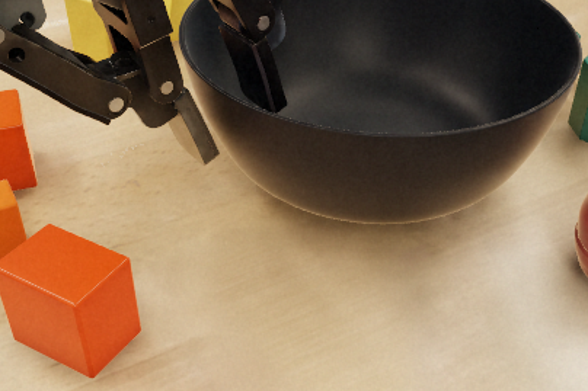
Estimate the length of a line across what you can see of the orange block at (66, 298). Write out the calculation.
Actual span ≈ 4.4 cm
Opposite edges: (39, 351), (95, 243)
Span in pixels = √((95 - 39)² + (351 - 243)²) = 122 px
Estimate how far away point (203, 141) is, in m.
0.305
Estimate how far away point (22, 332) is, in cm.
28.2
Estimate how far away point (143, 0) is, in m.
0.250
